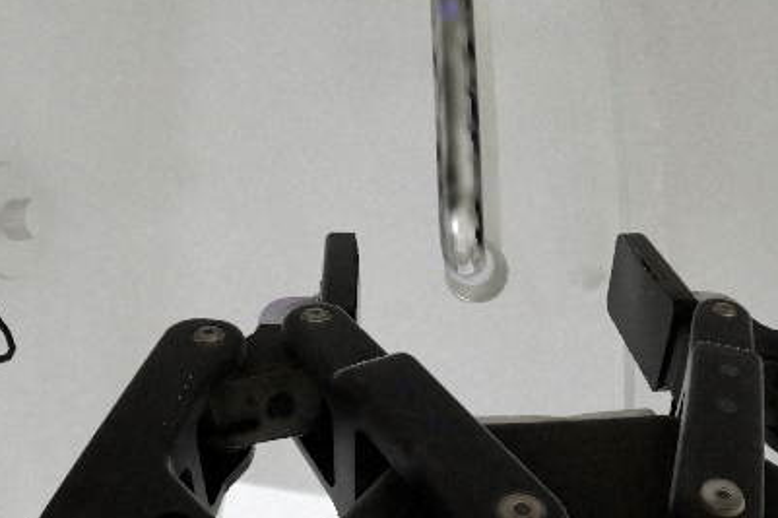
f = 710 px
320 millimetres forward along the gripper axis — would that still leave it short of the point at (460, 189)?
Answer:
Nope.
How far would my fingertips travel in a straight line to get to the point at (458, 194)?
Answer:
Around 146 millimetres to the point at (458, 194).
